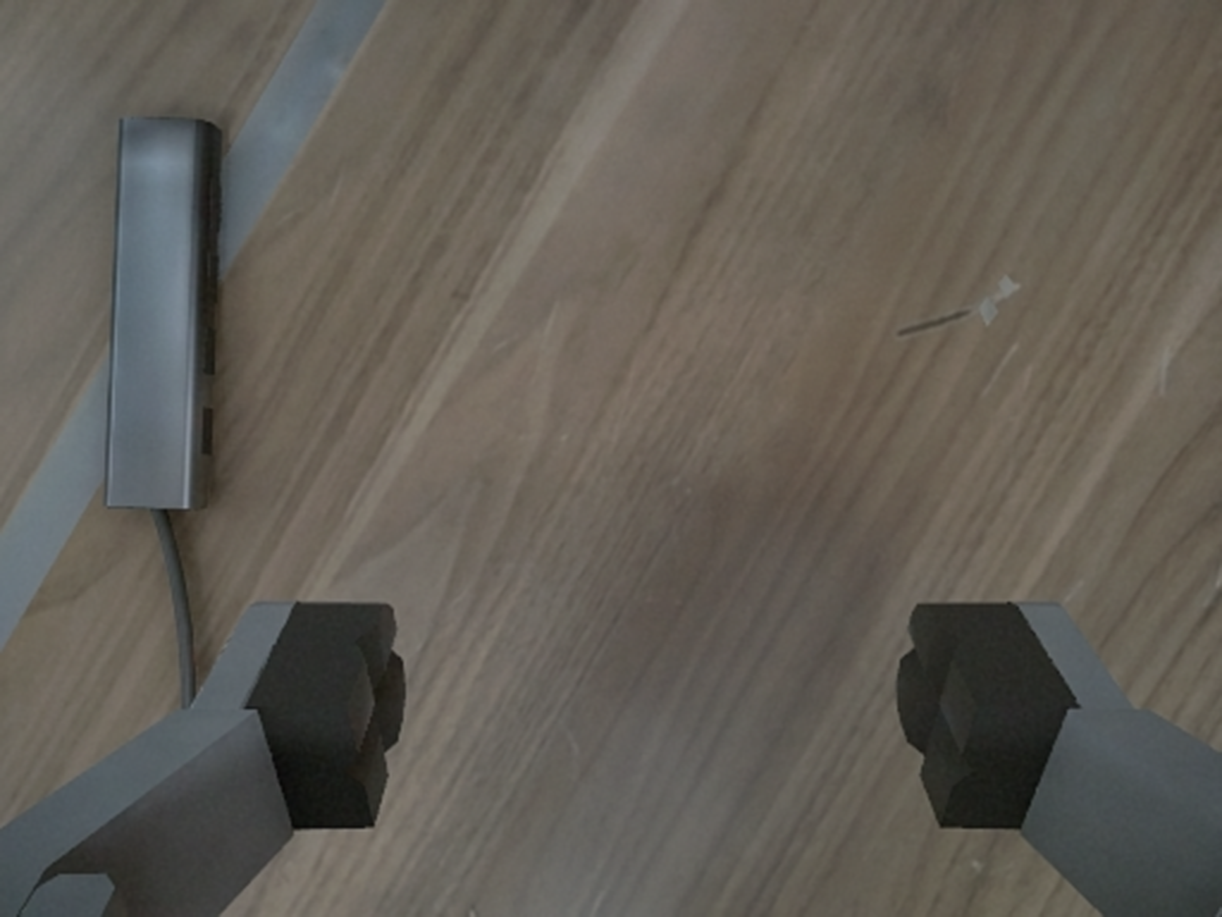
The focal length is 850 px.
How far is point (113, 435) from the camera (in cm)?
23.9
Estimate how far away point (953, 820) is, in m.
0.09
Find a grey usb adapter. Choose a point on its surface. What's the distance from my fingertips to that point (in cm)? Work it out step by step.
Where the fingertips would meet: pixel (651, 636), depth ≈ 9.9 cm
Grey usb adapter: pixel (165, 282), depth ≈ 24.0 cm
Ahead = object depth - fingertip depth = 24.0 - 9.9 = 14.1 cm
Right of the fingertips ≈ -13.1 cm
Down from the fingertips ≈ -7.0 cm
Distance = √(ahead² + right² + down²) = √(14.1² + (-13.1)² + (-7.0)²) = 20.5 cm
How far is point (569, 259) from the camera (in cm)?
25.0
